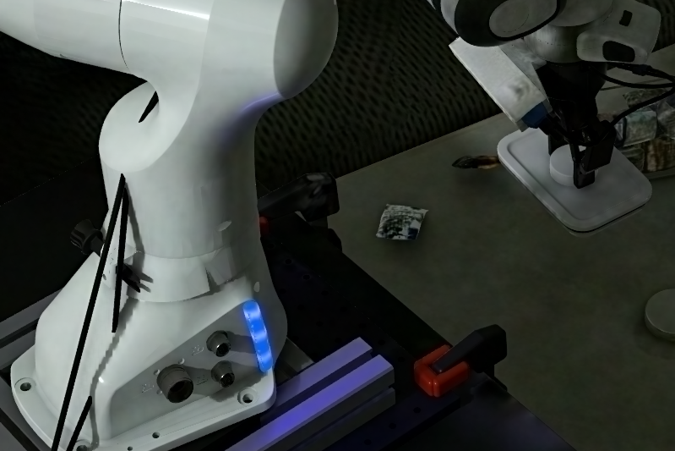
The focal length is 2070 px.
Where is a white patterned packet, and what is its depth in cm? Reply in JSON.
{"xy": [394, 220], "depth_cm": 220.7}
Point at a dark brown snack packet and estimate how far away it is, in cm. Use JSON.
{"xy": [475, 164], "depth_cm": 224.7}
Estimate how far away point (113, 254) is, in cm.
152.0
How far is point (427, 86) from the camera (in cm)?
246.9
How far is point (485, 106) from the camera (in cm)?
247.6
